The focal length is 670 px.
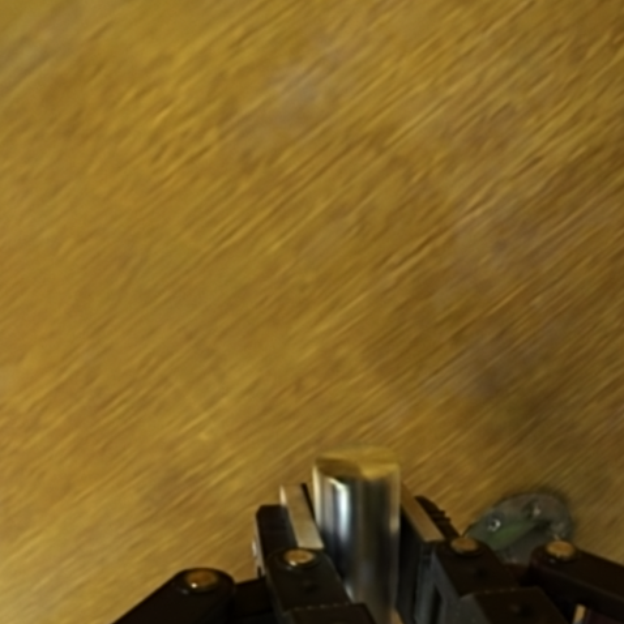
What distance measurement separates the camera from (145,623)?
0.303ft

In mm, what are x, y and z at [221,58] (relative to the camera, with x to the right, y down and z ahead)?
(-21, -63, 155)

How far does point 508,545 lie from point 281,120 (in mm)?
154

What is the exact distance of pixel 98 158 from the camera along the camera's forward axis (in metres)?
0.15

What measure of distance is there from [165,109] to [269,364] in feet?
0.24

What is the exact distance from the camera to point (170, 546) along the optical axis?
18.5 centimetres

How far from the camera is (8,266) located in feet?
0.51

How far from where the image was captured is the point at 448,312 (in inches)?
7.32

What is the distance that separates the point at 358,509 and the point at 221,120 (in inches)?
3.83

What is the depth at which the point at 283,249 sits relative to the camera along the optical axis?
0.560 ft

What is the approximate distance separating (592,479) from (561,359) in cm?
5.0

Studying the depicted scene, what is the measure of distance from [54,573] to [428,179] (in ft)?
0.52

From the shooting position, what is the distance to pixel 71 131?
15.1 centimetres

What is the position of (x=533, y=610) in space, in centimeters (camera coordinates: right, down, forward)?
(3.4, 4.4, 9.0)

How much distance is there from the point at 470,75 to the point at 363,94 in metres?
0.03

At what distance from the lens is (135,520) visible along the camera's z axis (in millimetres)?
180

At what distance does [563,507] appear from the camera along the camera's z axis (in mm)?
212

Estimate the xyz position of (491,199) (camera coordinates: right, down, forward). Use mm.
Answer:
(51, -32, 181)
